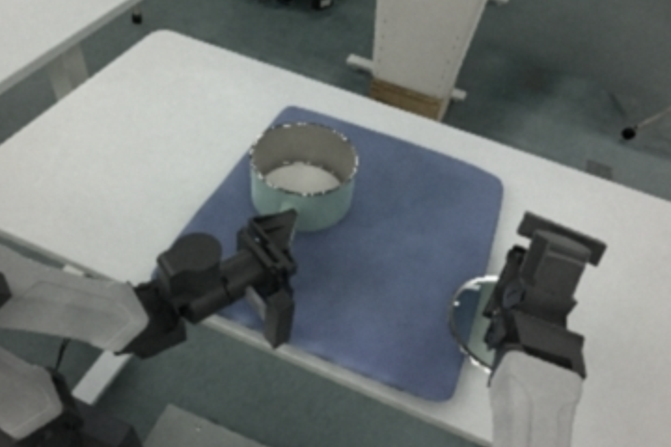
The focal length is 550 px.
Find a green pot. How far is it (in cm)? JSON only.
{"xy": [299, 161], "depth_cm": 96.9}
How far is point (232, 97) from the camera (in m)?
1.097
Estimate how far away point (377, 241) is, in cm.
87.8
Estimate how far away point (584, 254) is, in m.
0.517
